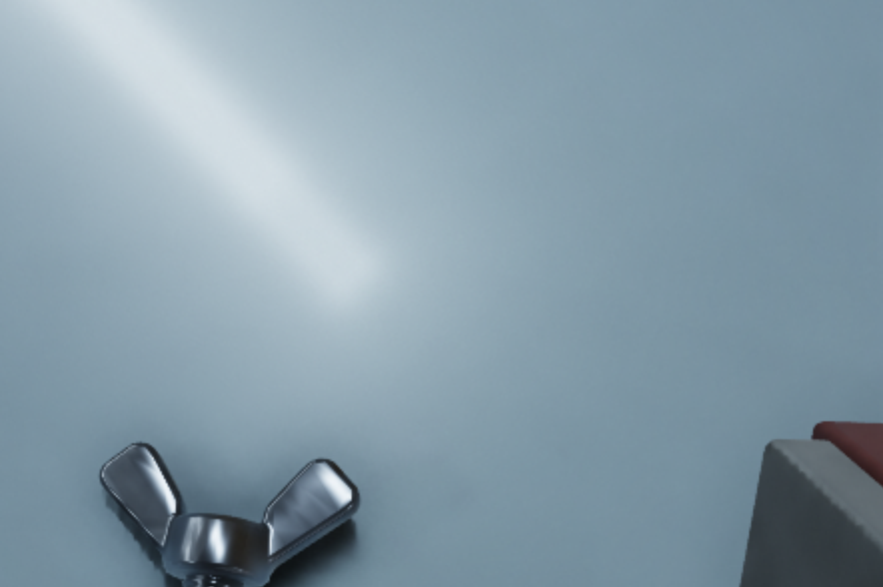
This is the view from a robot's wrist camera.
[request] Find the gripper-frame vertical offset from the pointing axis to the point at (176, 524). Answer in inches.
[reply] You'd move 0.7 in down.
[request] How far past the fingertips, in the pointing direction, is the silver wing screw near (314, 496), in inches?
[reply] The silver wing screw near (314, 496): 1.8 in.
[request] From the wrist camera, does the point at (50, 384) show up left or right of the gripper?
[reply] Looks like left.
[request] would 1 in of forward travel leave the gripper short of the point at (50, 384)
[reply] yep
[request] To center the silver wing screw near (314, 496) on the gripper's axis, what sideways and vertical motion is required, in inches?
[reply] Move 0.3 in right and 0.6 in down.
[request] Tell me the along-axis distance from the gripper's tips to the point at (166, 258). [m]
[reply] I'd say 0.063 m.
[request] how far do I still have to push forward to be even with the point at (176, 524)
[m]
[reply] Around 0.044 m forward.
